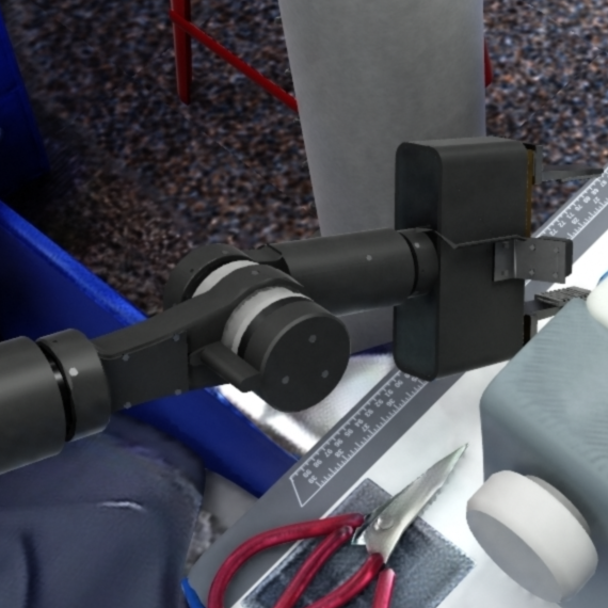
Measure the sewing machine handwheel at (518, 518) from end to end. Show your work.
Real span ≈ 7.3 cm
Edges: (483, 483), (584, 584)
Apparent span = √((584 − 483)² + (584 − 483)²) = 143 px
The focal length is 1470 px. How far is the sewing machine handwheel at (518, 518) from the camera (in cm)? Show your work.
Depth = focal length × real span ÷ apparent span = 1470 × 7.3 ÷ 143 = 75.0 cm
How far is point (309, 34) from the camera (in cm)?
122.8
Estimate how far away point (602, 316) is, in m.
0.795
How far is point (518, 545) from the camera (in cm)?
74.7
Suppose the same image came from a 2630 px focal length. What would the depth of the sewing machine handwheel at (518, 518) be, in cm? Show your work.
Depth = focal length × real span ÷ apparent span = 2630 × 7.3 ÷ 143 = 134.3 cm
